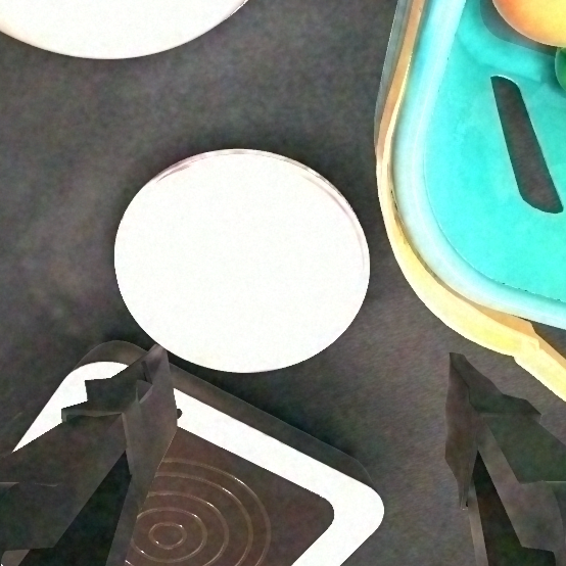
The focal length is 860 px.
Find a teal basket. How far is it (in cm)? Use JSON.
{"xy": [455, 221], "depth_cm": 21.4}
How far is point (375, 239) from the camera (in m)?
0.35
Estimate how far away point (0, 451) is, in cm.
38.8
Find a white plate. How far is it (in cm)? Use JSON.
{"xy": [244, 264], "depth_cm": 34.1}
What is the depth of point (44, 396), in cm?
37.4
